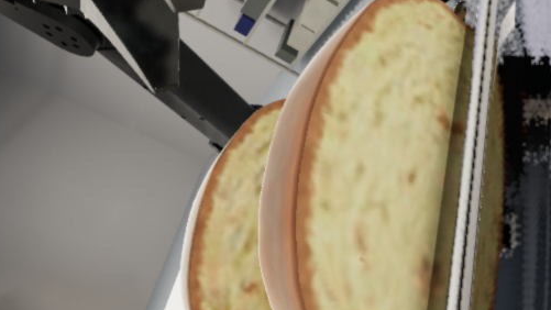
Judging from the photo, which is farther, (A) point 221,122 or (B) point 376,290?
(A) point 221,122

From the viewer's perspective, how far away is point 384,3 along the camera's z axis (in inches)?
4.86

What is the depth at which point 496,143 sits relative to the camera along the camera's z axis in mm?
101

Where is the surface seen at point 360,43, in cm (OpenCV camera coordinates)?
(1.9, -2.5, 11.5)

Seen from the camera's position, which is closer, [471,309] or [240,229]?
[471,309]

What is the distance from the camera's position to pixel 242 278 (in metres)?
0.156

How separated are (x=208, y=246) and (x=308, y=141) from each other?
69 mm

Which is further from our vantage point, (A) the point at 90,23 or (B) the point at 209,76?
(B) the point at 209,76

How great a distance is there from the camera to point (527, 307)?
0.257ft

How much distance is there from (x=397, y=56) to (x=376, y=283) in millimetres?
54

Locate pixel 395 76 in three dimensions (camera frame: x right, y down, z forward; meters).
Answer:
(0.028, -0.018, 0.118)

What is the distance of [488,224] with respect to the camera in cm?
9.3

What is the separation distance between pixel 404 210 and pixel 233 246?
0.068 m

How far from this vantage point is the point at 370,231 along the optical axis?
3.94 inches

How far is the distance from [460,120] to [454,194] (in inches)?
0.81

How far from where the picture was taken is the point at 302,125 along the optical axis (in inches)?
4.01

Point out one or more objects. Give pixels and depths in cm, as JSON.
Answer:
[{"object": "bread slice", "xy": [365, 101], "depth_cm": 11.1}]

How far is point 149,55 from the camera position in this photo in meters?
0.203
